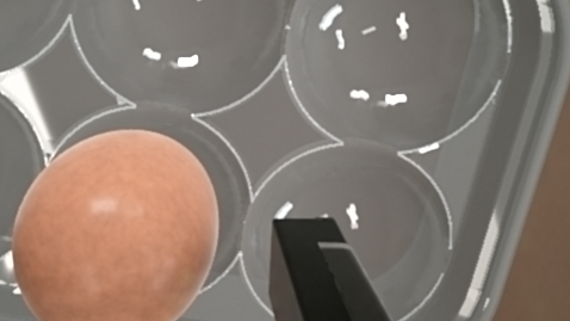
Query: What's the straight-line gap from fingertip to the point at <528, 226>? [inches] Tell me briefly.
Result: I'd put it at 4.2 inches.
